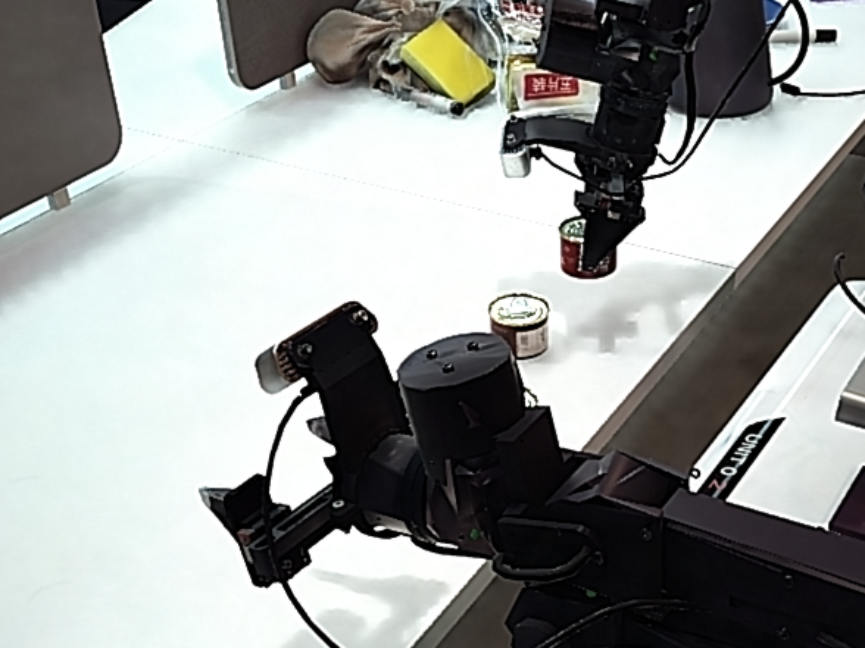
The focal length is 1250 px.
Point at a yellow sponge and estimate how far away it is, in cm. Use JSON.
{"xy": [449, 60], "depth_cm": 155.7}
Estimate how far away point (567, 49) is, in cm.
97.6
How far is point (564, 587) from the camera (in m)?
0.659
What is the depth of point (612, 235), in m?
1.073
